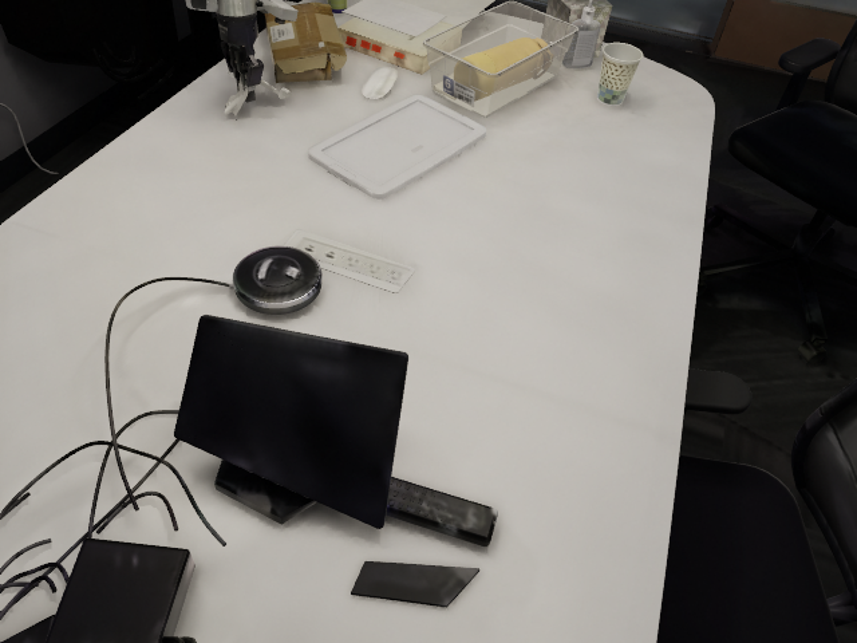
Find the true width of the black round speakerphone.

0.5 ft

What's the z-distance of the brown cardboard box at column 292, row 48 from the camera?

5.2 ft

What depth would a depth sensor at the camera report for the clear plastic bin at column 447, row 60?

5.0 ft

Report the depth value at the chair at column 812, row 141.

6.4 ft

